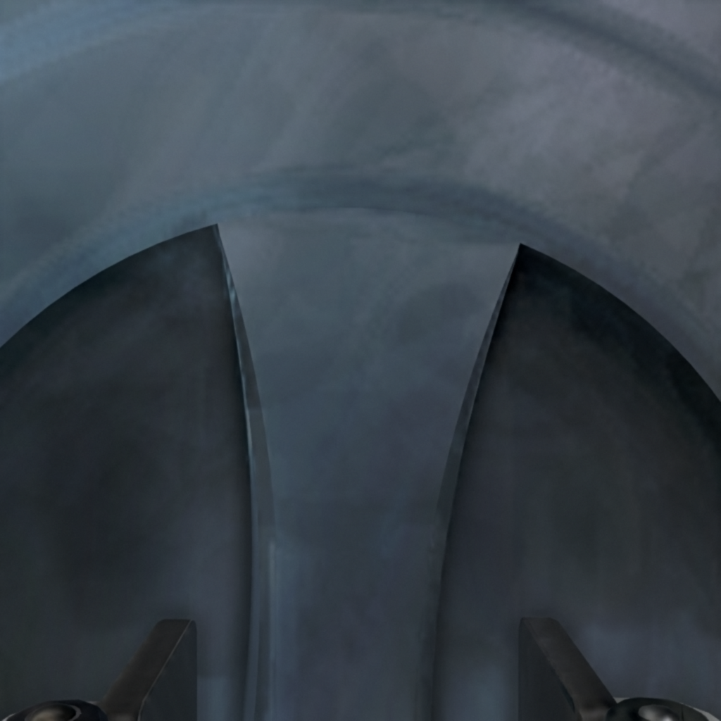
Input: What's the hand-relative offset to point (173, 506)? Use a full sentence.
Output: Reaching point (173, 506) means the fingers travel 0.034 meters to the left, 0.025 meters up and 0.010 meters forward.
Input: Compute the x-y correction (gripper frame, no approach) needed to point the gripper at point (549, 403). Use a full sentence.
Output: The in-plane displacement from the gripper axis to point (549, 403) amounts to 0.034 meters to the right and 0.044 meters up.
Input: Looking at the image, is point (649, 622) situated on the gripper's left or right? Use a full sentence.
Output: To grasp point (649, 622), the jaws have to slide right.
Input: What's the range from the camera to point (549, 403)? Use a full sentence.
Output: The distance between the lens and point (549, 403) is 0.146 meters.
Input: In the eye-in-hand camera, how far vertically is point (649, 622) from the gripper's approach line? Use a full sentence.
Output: The TCP, moving up or down in the tool frame to center on point (649, 622), needs to go 0.005 meters up.
